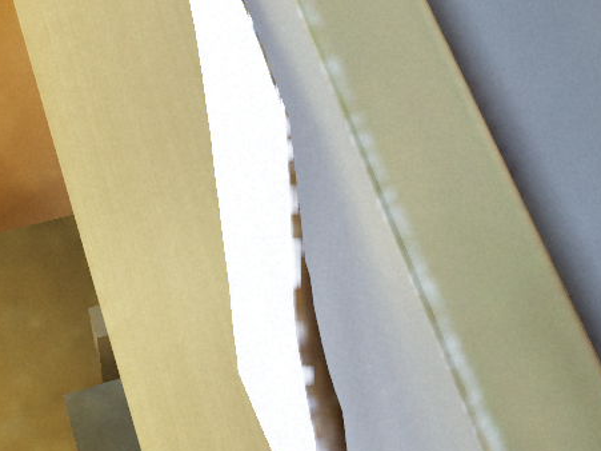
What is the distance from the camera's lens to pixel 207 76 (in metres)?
0.272

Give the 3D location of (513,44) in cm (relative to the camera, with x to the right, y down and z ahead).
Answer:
(4.6, -3.9, 22.4)

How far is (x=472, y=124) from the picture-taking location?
0.183 meters

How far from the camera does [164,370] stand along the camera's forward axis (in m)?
0.632

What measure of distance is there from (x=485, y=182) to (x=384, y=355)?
0.039 meters

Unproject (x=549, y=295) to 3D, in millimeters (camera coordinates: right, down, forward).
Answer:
(40, 11, 170)

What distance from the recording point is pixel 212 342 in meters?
0.408

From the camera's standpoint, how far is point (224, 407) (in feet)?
1.384

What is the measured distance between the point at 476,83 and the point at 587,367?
2.95 inches

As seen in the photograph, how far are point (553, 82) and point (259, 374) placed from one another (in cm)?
13.5

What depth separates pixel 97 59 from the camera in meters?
0.550

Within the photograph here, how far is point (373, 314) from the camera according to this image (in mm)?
196

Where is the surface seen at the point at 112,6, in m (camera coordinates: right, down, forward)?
(-0.078, -0.091, 0.441)

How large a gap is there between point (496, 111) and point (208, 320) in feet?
0.693

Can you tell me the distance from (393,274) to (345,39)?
4.3 centimetres

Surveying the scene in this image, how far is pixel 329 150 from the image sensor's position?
0.196 meters

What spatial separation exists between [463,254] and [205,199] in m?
0.179

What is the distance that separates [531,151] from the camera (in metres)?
0.212
